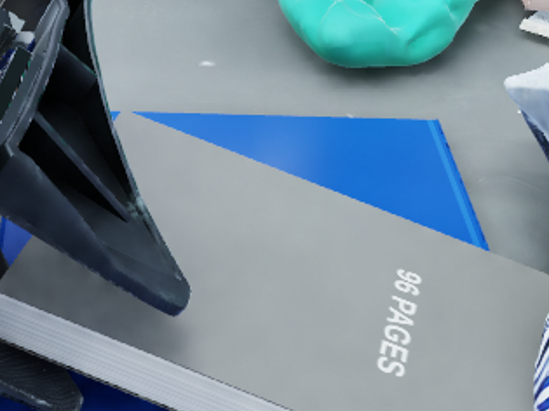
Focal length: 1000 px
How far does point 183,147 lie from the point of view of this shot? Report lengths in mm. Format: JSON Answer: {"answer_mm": 435}
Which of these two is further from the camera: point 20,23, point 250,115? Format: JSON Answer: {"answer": "point 250,115"}
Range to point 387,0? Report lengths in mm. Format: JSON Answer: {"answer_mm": 619}
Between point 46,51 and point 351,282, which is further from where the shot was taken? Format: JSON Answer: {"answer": "point 351,282"}
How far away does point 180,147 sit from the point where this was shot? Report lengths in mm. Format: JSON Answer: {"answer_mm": 435}
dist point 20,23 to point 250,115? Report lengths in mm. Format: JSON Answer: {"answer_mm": 201}
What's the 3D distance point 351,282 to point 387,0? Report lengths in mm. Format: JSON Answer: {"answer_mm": 271}
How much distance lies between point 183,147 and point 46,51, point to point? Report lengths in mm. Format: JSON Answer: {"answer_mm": 118}
